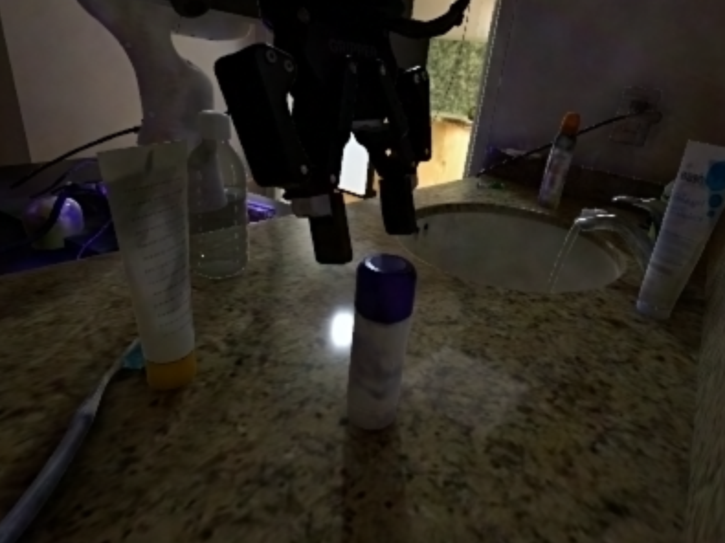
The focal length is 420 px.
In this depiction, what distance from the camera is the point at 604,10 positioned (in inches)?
33.55

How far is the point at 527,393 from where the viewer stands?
0.33 m

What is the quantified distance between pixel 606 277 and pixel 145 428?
2.376 feet

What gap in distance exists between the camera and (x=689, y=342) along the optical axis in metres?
0.41

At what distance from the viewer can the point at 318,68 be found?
0.658 feet

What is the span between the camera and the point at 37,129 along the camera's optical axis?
1.26 meters

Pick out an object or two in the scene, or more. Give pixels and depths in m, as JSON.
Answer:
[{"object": "white tube", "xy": [694, 202], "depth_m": 0.404}, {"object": "toothbrush", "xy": [37, 488], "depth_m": 0.224}, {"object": "white bottle", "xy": [380, 400], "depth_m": 0.271}]

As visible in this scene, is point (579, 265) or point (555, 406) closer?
point (555, 406)

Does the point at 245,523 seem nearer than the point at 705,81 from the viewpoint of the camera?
Yes

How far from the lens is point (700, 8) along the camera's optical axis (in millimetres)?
746

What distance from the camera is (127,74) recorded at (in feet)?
4.47

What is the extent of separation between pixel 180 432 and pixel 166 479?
0.03 meters

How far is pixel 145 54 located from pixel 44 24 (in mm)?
807

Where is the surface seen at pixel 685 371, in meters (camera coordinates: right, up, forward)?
(0.304, -0.093, 0.365)

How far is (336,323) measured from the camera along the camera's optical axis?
0.40 meters

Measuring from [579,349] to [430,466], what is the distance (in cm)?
21.4

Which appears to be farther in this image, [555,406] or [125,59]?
[125,59]

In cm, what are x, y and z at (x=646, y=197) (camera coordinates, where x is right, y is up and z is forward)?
(65.0, 16.8, 88.3)
